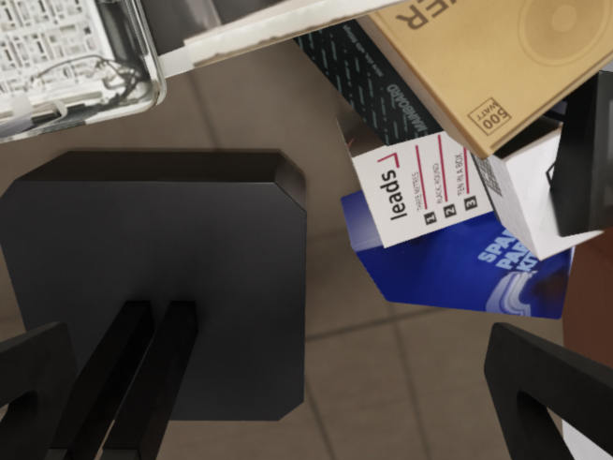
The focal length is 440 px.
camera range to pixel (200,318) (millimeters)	938
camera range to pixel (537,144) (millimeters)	548
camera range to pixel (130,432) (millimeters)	625
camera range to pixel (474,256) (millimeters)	871
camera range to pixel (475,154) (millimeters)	436
